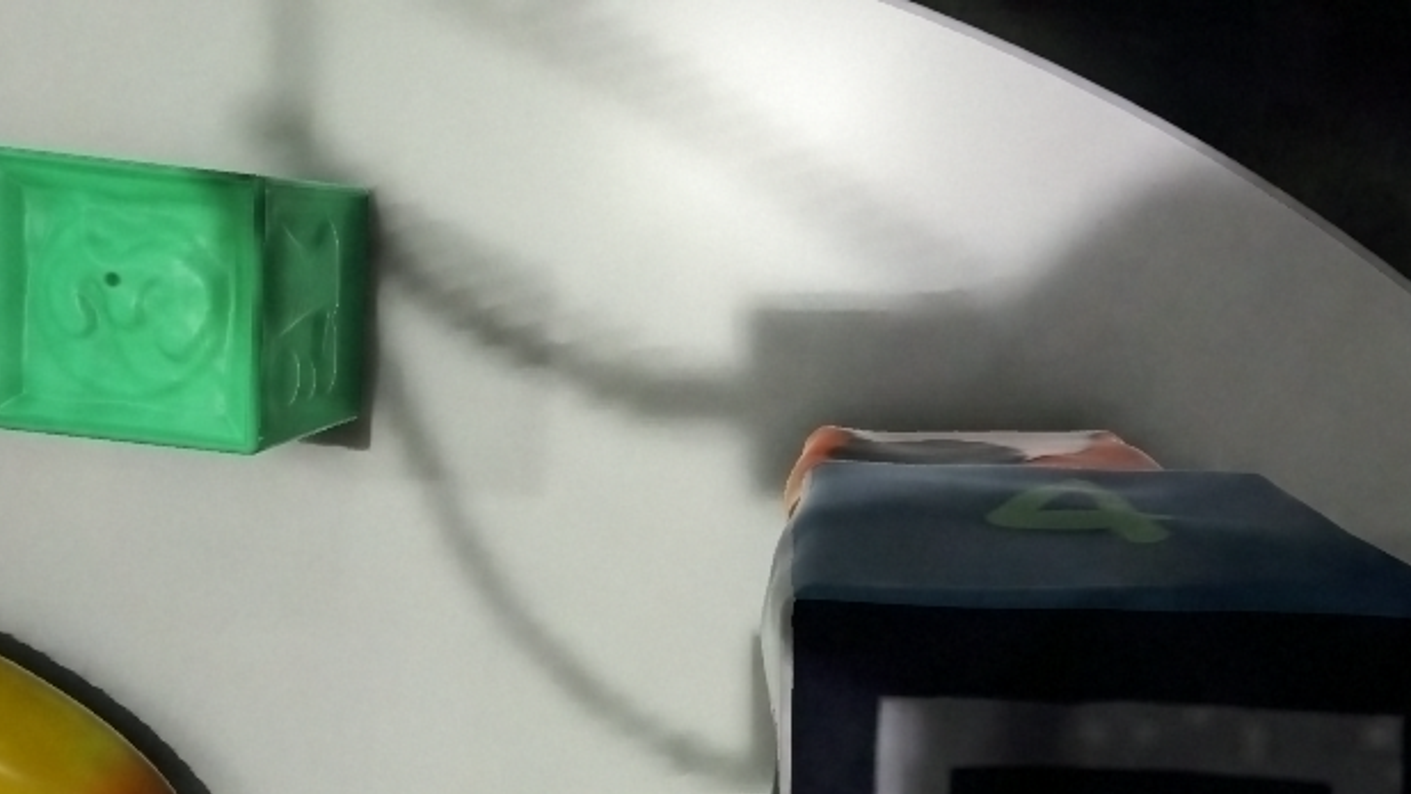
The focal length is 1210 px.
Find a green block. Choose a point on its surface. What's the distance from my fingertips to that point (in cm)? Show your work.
Where the fingertips would meet: pixel (1067, 792), depth ≈ 16.9 cm
Green block: pixel (69, 342), depth ≈ 23.4 cm
Ahead = object depth - fingertip depth = 23.4 - 16.9 = 6.5 cm
Right of the fingertips ≈ -18.2 cm
Down from the fingertips ≈ -7.1 cm
Distance = √(ahead² + right² + down²) = √(6.5² + (-18.2)² + (-7.1)²) = 20.6 cm
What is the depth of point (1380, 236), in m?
1.00
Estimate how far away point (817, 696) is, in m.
0.13
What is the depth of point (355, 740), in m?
0.30
